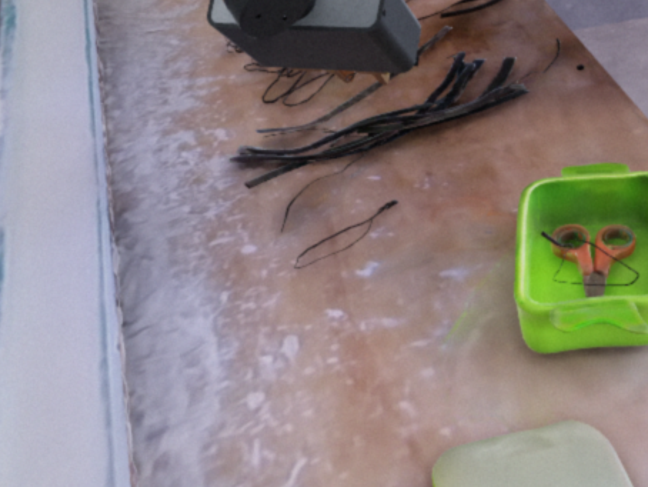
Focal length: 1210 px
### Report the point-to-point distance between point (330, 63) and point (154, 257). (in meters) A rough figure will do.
Around 0.22 m

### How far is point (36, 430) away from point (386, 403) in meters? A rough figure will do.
Around 0.24 m

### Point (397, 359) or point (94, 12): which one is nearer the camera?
Point (397, 359)

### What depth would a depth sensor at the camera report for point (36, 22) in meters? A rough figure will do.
Around 1.37 m

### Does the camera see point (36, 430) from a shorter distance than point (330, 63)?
Yes

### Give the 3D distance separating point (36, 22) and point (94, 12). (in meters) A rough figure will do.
Around 0.10 m

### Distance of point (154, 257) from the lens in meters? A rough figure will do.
Around 1.04 m

